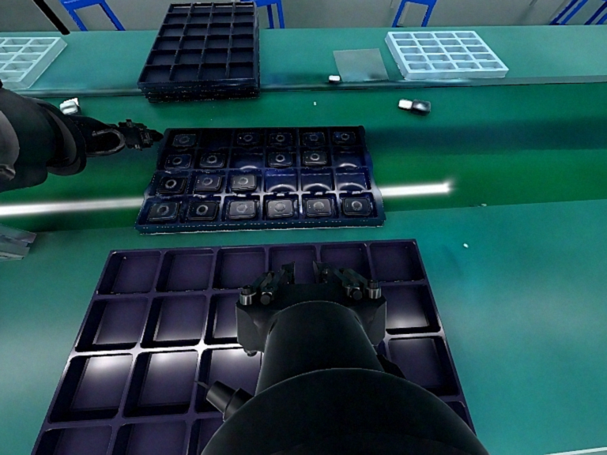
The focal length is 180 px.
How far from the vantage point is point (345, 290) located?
116mm

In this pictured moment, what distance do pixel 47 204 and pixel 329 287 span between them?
573 millimetres

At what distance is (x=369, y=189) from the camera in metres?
0.361

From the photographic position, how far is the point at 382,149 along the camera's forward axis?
435 mm

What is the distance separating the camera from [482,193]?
39.0cm

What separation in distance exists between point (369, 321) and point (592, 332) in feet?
1.528

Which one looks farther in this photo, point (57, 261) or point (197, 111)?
point (197, 111)

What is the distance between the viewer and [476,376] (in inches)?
10.30

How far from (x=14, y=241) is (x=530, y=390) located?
0.828m

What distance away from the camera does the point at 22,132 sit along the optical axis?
0.174 m

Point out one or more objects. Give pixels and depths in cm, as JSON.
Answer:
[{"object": "black compartment tray", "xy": [331, 181], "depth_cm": 38.4}]

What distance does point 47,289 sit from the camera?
0.298 meters

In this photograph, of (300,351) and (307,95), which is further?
(307,95)

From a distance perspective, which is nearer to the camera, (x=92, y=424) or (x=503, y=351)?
(x=92, y=424)

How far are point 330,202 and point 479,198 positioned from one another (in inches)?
12.45

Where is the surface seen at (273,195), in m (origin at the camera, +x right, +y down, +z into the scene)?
(-0.058, -0.061, 0.355)

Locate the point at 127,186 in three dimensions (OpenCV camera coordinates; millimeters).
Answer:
(-364, -86, 382)

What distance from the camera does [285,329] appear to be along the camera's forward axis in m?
0.074
